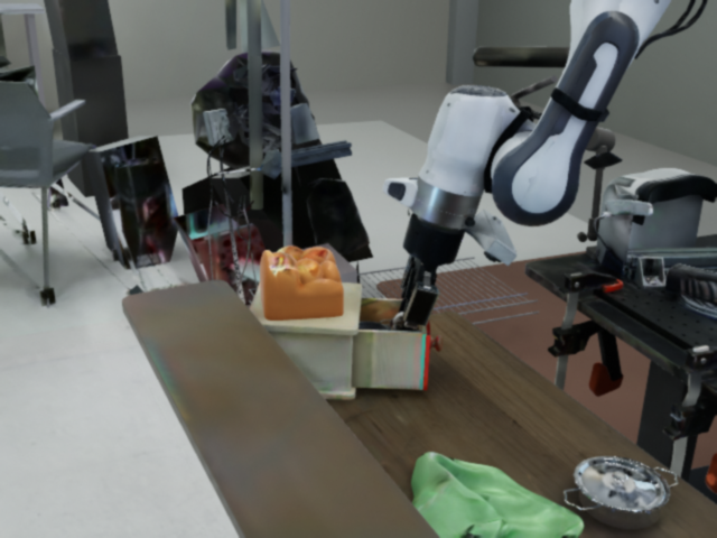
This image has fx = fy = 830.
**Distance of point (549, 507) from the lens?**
91.1 cm

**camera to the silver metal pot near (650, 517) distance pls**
89.8 cm

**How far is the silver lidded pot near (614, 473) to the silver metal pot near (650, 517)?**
5.7 cm

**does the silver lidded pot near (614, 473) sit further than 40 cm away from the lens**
yes

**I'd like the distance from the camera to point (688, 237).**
144.4 cm

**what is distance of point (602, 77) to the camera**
94.0 cm

